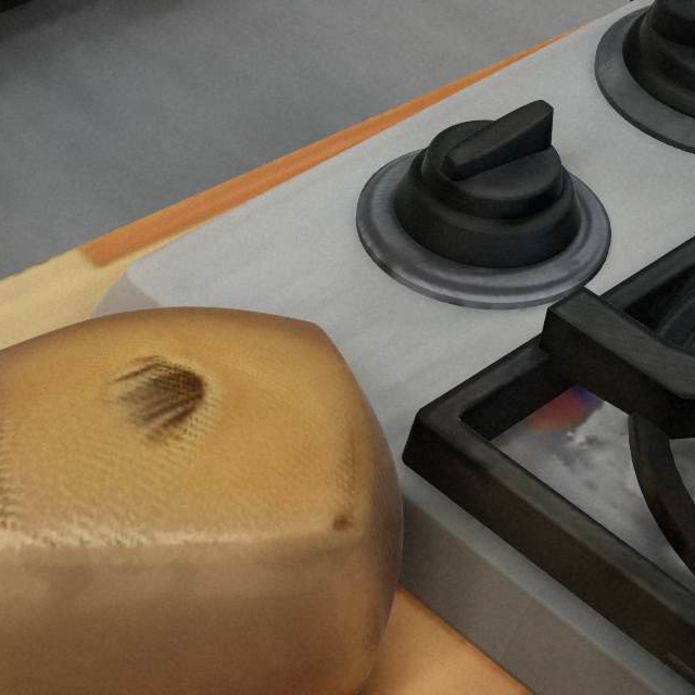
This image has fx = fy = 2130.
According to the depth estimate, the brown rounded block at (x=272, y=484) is 12.5 in from the camera.
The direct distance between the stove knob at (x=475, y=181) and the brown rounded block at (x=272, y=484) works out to 4.4 in.
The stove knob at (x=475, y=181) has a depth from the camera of 16.0 in.
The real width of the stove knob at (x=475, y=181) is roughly 1.4 in.
